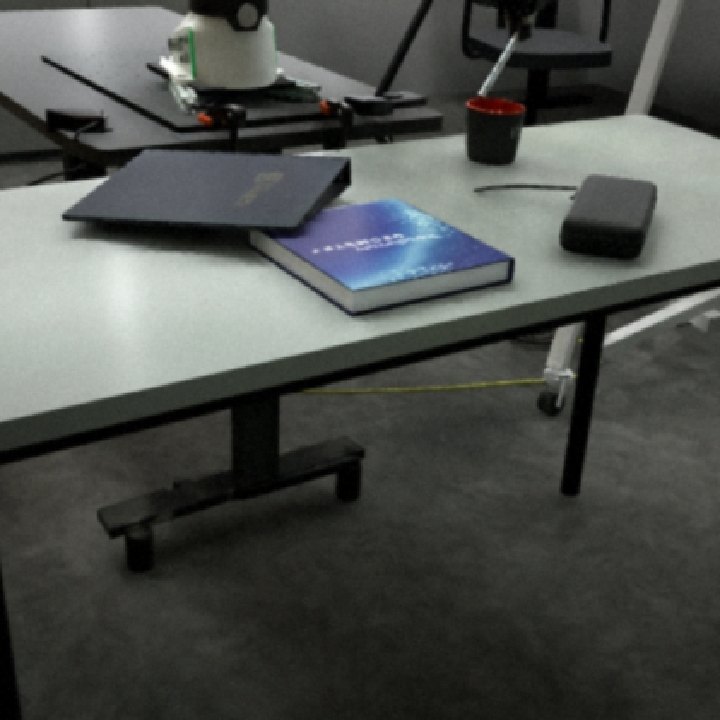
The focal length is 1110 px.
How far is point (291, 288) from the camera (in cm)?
120.7
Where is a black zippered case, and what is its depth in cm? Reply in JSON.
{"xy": [609, 226], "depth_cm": 133.0}
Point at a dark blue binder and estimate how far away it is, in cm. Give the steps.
Position in the image: (173, 192)
Opposite edges: (99, 185), (338, 195)
Span in the image = √((338 − 99)² + (195 − 185)²) = 239 px
Actual span ≈ 29.6 cm
Distance = focal length × actual span / span in the image = 1110 × 29.6 / 239 = 137.5 cm
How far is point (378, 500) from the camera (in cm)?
218.6
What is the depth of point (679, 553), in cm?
209.8
